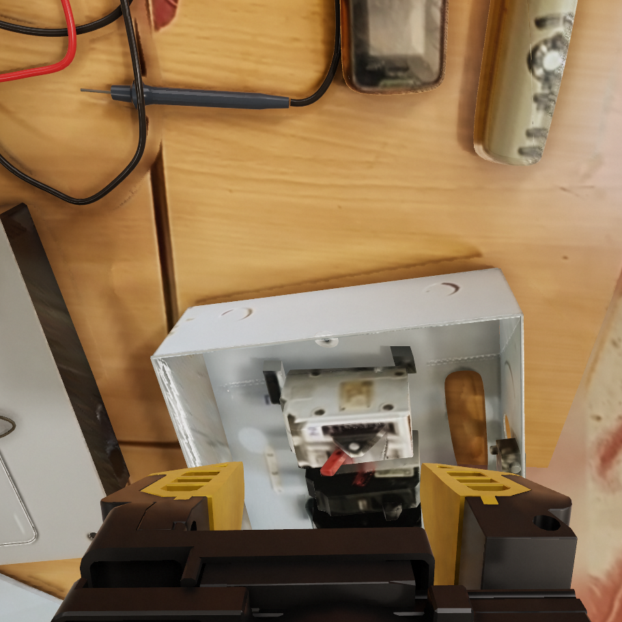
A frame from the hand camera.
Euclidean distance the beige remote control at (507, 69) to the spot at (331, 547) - 277 millimetres
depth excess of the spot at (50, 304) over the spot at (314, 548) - 271 millimetres
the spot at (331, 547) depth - 110 millimetres
